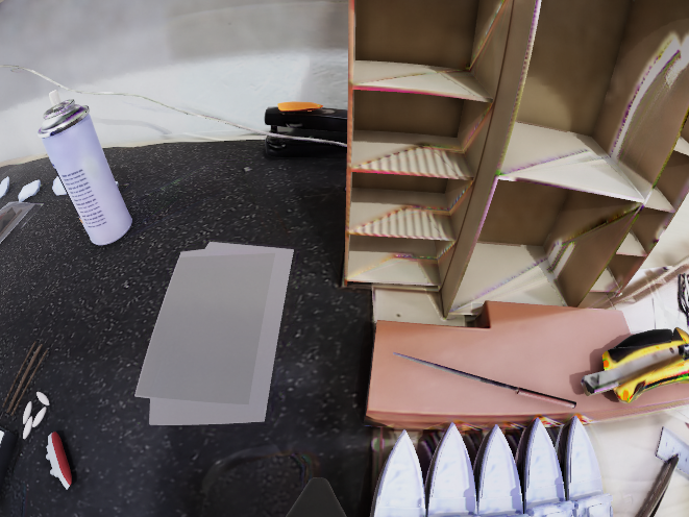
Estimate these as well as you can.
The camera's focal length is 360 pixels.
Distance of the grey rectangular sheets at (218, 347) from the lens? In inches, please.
9.6 in
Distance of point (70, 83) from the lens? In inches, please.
16.7 in
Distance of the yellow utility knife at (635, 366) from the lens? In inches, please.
7.4 in
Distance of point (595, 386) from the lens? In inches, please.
7.2 in
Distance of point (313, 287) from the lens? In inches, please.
11.4 in
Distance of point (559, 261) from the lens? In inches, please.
11.2 in
